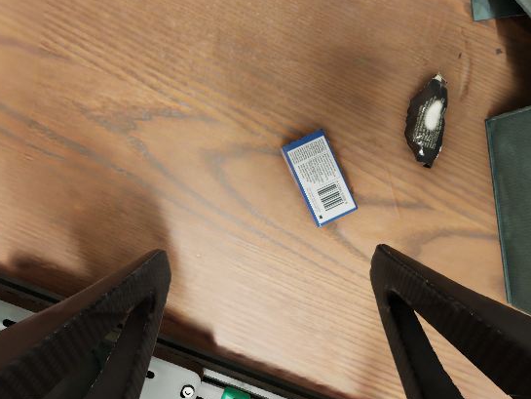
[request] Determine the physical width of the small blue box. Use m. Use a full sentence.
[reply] A gripper closing on the small blue box needs an opening of about 0.040m.
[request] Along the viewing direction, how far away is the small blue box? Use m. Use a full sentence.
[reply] The distance between the lens and the small blue box is 0.218m.
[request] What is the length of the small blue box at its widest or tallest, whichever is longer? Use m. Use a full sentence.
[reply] At full length, the small blue box measures close to 0.075m.
